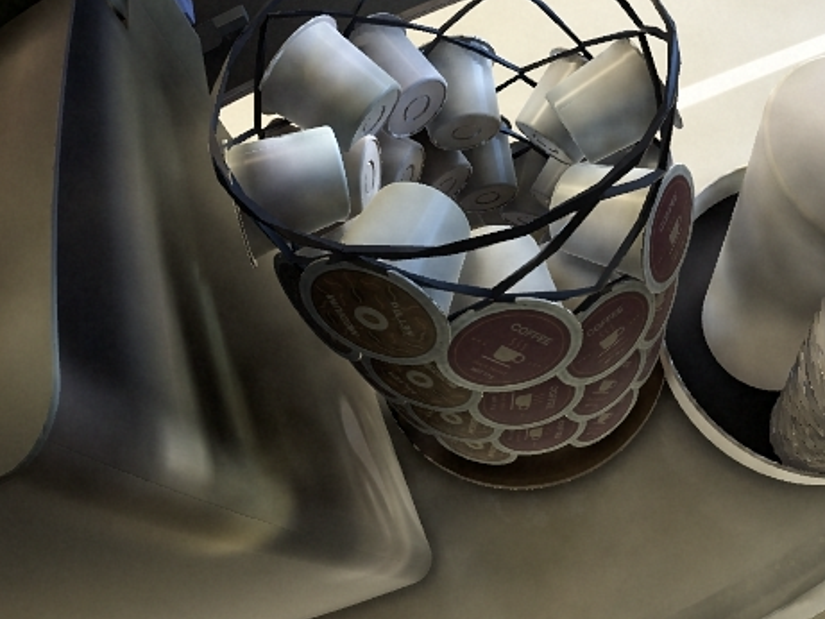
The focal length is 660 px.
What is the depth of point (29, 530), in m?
0.13
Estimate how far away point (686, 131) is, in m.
0.51
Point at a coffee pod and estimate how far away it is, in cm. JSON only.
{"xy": [473, 102], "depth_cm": 31.0}
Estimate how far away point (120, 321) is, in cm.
14.8
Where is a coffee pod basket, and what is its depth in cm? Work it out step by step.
Pixel: (462, 381)
Edges: (241, 233), (694, 187)
Size in the image = √((694 − 241)² + (233 − 187)²) = 455 px
True size ≈ 16.5 cm
Depth = focal length × true size / size in the image = 660 × 16.5 / 455 = 23.9 cm
